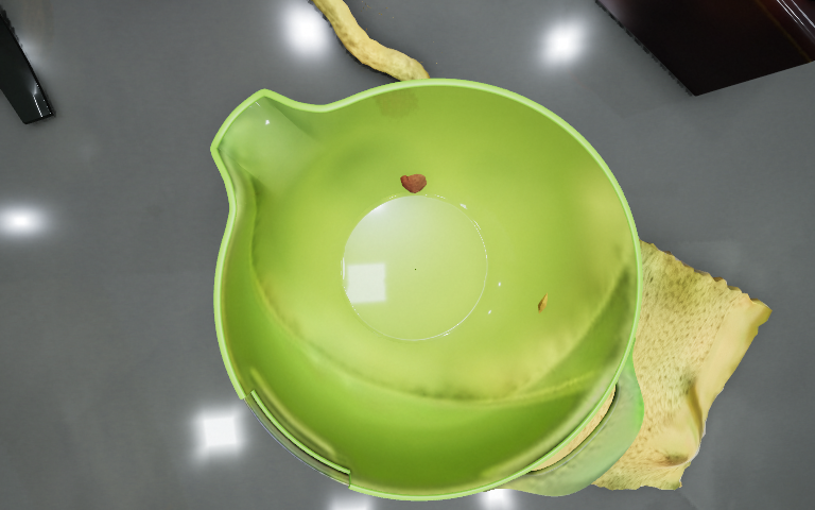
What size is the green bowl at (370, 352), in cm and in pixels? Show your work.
Actual size ≈ 19.3 cm
Edge pixels: (213, 293), (643, 285)
Apparent size = sqrt((643 - 213)^2 + (293 - 285)^2) = 430 px
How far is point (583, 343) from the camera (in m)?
0.20
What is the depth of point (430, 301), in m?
0.26
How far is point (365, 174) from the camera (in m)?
0.22
